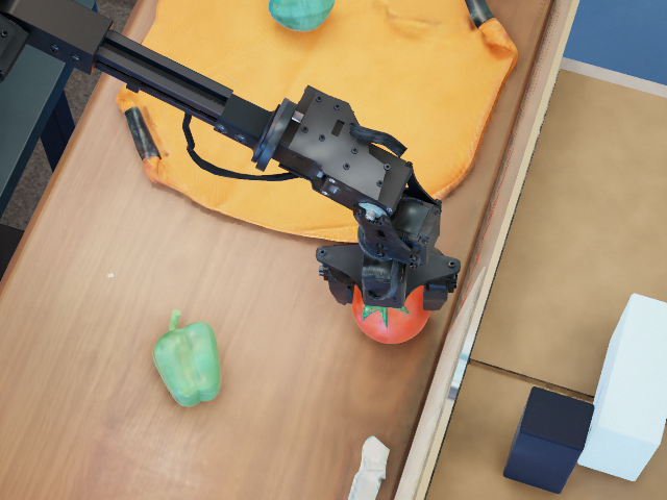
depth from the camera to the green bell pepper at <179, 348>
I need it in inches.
42in.
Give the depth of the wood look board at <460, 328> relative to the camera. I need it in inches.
39in.
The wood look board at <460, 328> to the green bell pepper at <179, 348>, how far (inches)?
8in.
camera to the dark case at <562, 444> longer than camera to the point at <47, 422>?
No.
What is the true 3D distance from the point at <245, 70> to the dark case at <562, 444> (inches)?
19in.
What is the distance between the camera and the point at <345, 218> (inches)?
45in.
